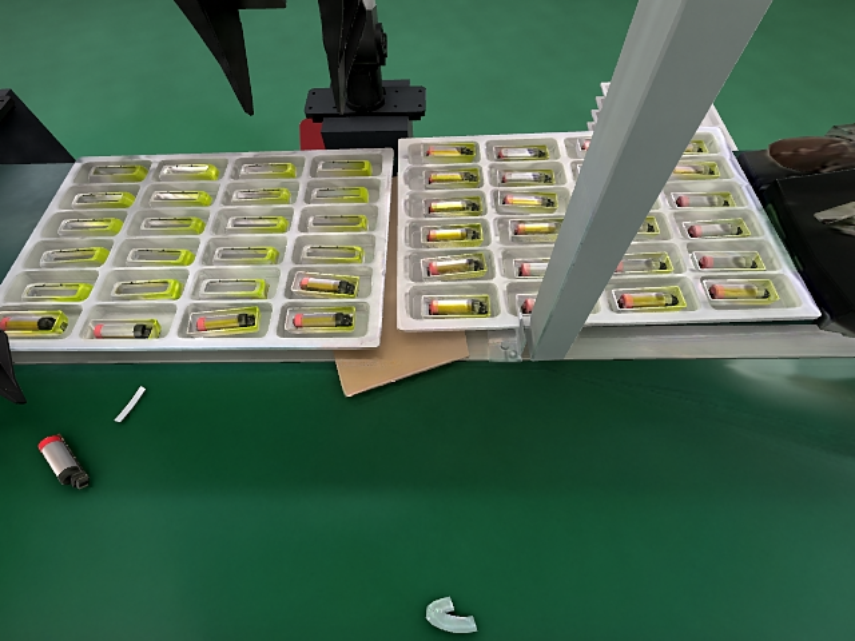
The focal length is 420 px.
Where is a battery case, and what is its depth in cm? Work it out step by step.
Position in the image: (123, 327)
Edge pixels: (85, 329), (161, 329)
Size in the image = 161 - 85 = 76 px
Physical size ≈ 8.2 cm
Depth = focal length · physical size / size in the image = 420 · 8.2 / 76 = 45.3 cm
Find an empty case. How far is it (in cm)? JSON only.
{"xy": [205, 171], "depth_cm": 61.8}
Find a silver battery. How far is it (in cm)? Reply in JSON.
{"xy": [64, 466], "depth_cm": 40.7}
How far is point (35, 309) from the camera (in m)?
0.493
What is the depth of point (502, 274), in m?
0.491
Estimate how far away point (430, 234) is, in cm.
52.1
